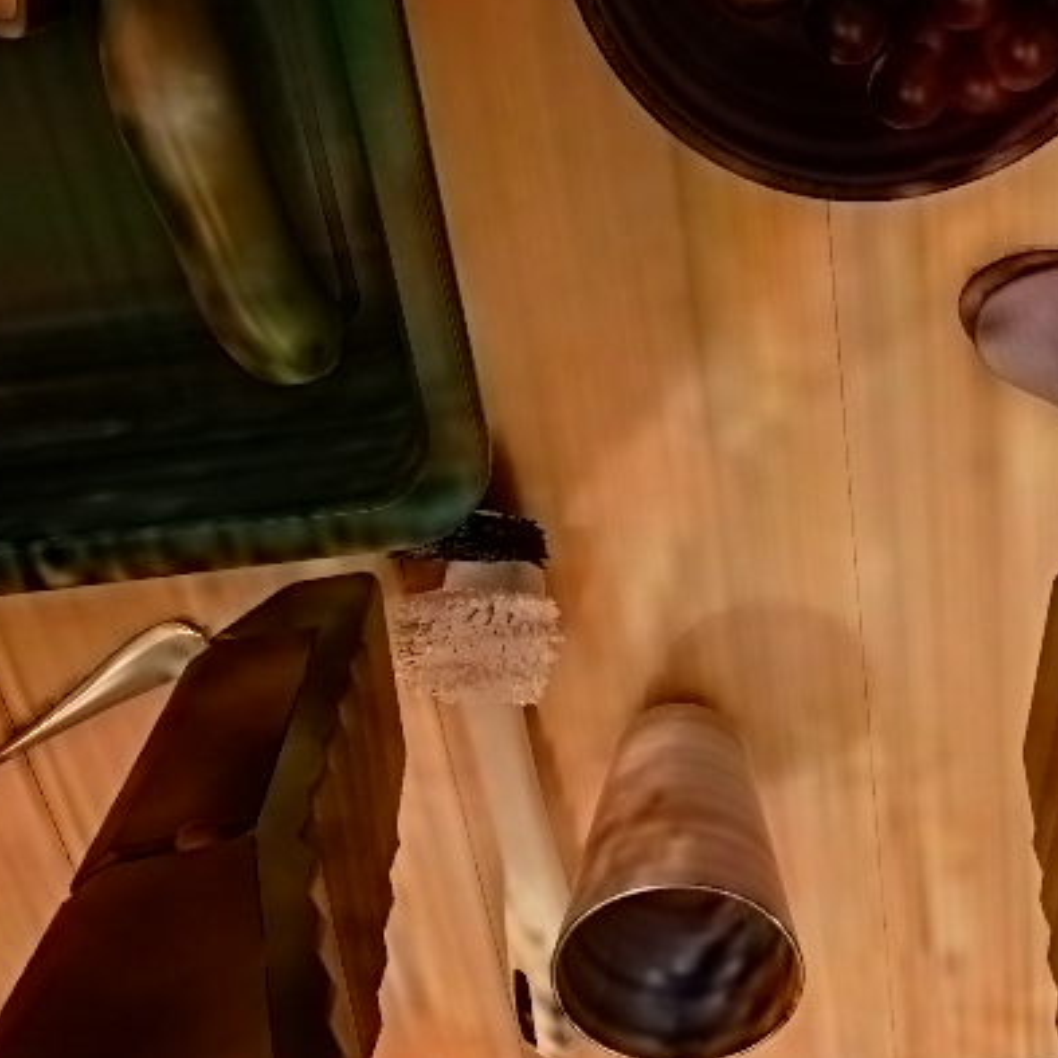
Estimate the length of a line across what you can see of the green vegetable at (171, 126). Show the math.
Actual span ≈ 3.5 cm
Edge pixels: (123, 140), (254, 104)
Span in the image = sqrt((254 - 123)^2 + (140 - 104)^2) = 136 px
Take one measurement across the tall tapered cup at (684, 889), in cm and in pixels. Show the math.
Actual span ≈ 6.8 cm
Edge pixels: (580, 858), (792, 921)
Span in the image = sqrt((792 - 580)^2 + (921 - 858)^2) = 221 px
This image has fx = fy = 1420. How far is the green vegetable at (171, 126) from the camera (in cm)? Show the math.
Distance = focal length * actual span / span in the image = 1420 * 3.5 / 136 = 36.5 cm
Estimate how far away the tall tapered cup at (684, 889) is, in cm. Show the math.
Distance = focal length * actual span / span in the image = 1420 * 6.8 / 221 = 43.7 cm
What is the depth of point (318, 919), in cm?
9.3
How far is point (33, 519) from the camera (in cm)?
39.4
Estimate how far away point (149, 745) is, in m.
0.11
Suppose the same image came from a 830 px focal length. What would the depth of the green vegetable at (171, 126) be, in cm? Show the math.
Distance = focal length * actual span / span in the image = 830 * 3.5 / 136 = 21.4 cm
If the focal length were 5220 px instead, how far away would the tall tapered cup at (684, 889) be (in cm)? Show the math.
Distance = focal length * actual span / span in the image = 5220 * 6.8 / 221 = 160.6 cm
